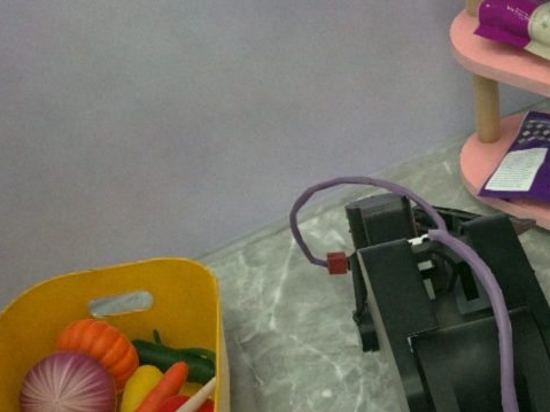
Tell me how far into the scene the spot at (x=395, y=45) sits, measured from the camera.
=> 113.7 cm
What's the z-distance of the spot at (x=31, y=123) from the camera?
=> 101.4 cm
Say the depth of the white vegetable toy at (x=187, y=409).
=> 85.5 cm
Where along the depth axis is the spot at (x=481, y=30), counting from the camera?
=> 98.1 cm
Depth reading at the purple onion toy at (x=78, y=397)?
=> 91.8 cm
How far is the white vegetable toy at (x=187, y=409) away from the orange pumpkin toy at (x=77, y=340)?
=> 15.4 cm
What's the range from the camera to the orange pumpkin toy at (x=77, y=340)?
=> 95.0 cm
